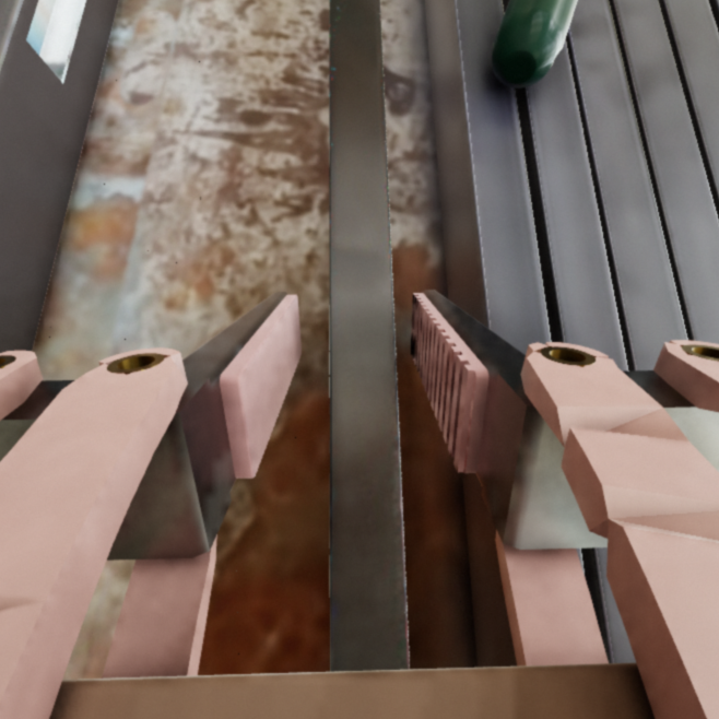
fingertip-to-long metal bar at (x=596, y=33) displacement ... 9 cm right / 9 cm up / 6 cm forward
the surface at (x=390, y=167) side relative to gripper (left/right) ... Right
EE-frame vertical error the surface at (x=390, y=167) ... 5 cm up
